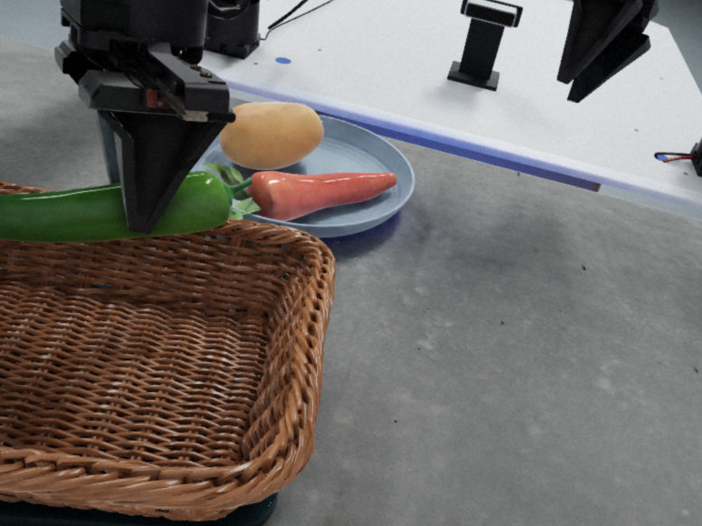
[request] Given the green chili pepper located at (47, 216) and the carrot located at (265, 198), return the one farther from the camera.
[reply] The carrot
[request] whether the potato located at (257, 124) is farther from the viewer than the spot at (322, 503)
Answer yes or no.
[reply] Yes
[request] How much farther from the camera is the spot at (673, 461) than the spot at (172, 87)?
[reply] 12.6 cm
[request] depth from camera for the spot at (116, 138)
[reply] 30.5 cm
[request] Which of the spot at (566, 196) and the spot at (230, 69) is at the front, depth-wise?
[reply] The spot at (566, 196)
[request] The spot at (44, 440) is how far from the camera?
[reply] 31.6 cm
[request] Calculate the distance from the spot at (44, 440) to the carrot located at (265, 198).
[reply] 23.2 cm
